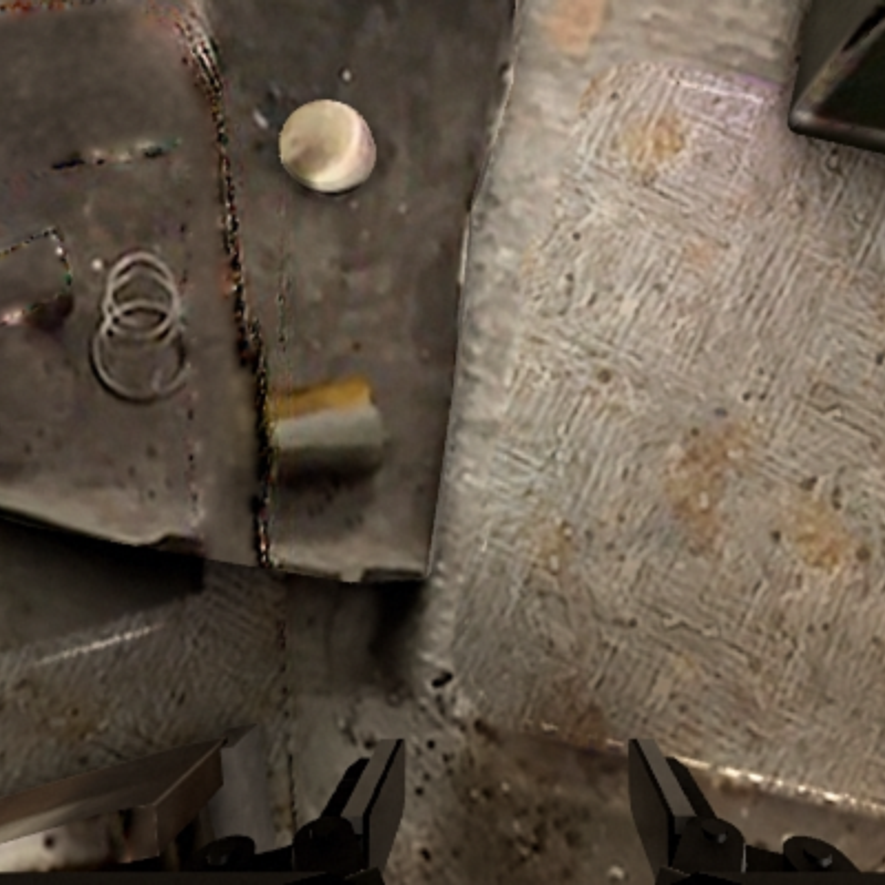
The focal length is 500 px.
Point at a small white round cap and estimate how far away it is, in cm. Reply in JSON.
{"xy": [339, 160], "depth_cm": 22.0}
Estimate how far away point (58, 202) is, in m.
0.230
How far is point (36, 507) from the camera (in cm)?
22.0
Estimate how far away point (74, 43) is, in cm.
23.6
